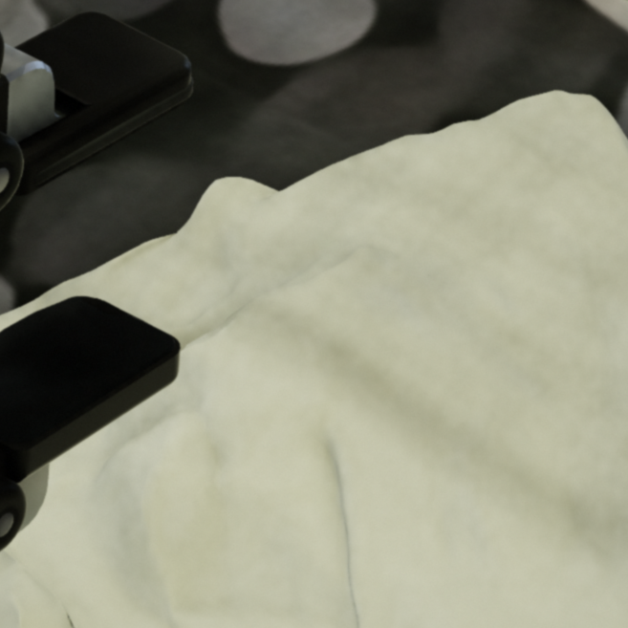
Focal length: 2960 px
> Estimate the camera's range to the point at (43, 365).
Estimated at 45.2 cm.
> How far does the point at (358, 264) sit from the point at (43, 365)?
approx 14.1 cm
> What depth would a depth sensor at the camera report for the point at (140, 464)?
Approximately 55.7 cm.
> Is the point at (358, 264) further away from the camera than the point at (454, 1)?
no
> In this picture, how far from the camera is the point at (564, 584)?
Roughly 54.4 cm from the viewpoint.
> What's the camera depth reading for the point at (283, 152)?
Around 65.2 cm.
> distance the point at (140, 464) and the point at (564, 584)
approx 8.2 cm
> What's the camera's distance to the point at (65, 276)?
The depth is 62.5 cm.
